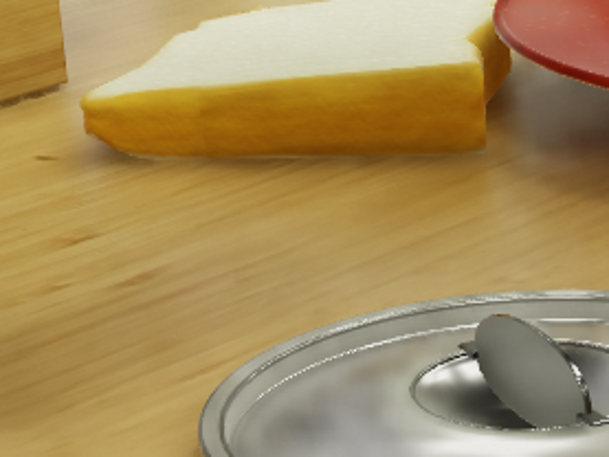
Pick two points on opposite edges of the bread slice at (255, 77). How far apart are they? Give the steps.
True span ≈ 11.4 cm
Endpoints: (114, 80), (507, 73)
Span in the image = √((507 − 114)² + (80 − 73)²) = 393 px
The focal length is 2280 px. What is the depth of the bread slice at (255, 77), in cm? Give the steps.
Depth = focal length × true span ÷ span in the image = 2280 × 11.4 ÷ 393 = 66.1 cm
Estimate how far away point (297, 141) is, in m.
0.611
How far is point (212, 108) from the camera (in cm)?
61.4
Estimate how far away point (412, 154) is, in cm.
60.7
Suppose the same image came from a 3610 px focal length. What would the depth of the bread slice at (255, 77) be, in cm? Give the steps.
Depth = focal length × true span ÷ span in the image = 3610 × 11.4 ÷ 393 = 104.7 cm
